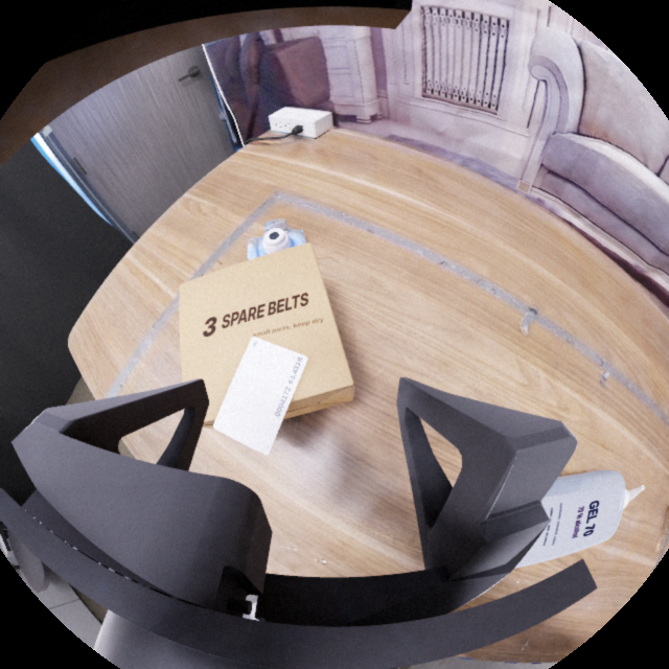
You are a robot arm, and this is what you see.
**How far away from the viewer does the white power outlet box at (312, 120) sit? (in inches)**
About 18.1 inches

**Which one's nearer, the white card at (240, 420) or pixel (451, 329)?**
The white card at (240, 420)

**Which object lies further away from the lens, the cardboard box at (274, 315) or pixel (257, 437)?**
The cardboard box at (274, 315)

